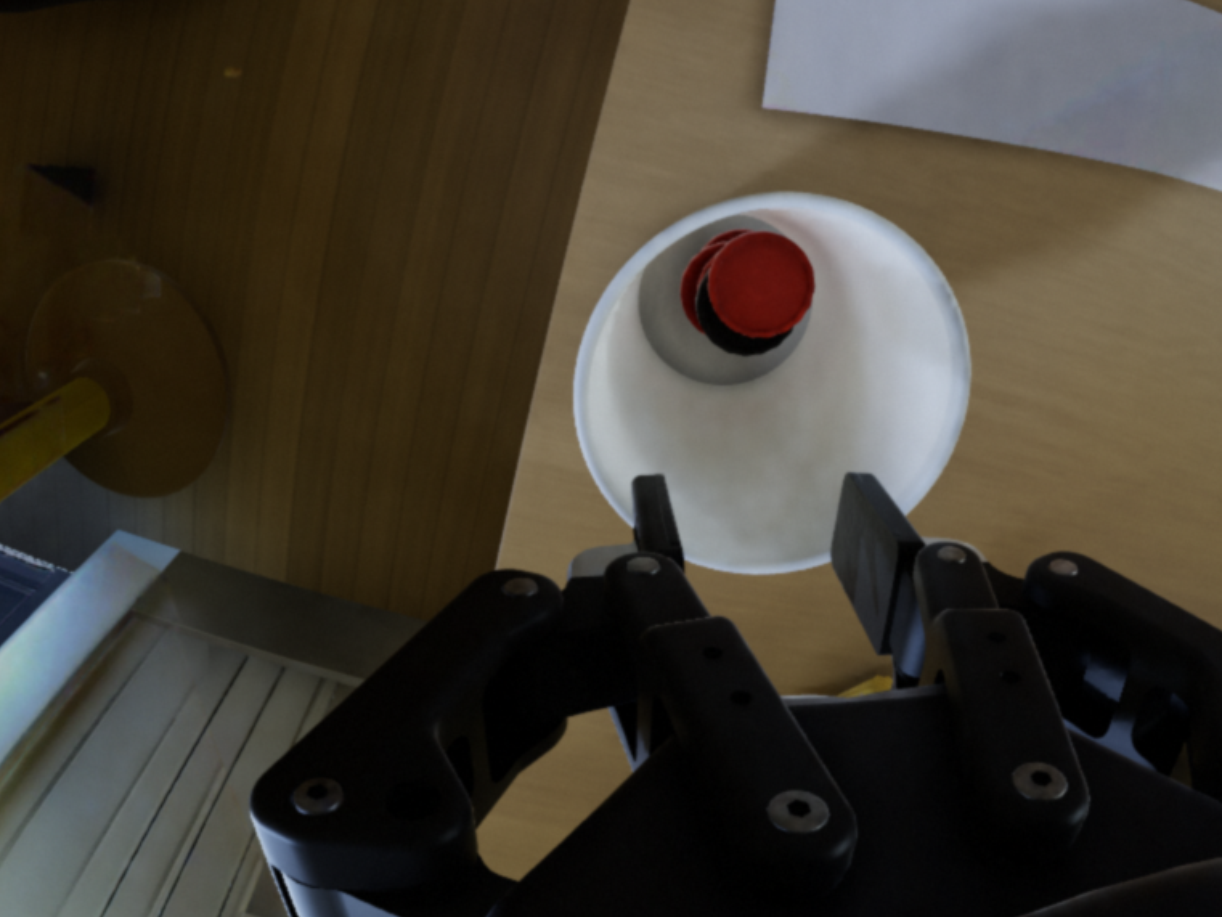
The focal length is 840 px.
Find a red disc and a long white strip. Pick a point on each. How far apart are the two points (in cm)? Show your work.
Red disc: at (745, 289), depth ≈ 24.6 cm
Long white strip: at (1012, 34), depth ≈ 25.7 cm
Difference in the image plane ≈ 14.1 cm
Depth difference = 25.7 − 24.6 = 1.1 cm
Straight-line distance = √(difference in the image plane² + depth difference²) = √(14.1² + 1.1²) = 14.1 cm
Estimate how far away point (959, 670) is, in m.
0.090
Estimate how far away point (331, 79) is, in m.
0.939
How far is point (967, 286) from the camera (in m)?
0.289
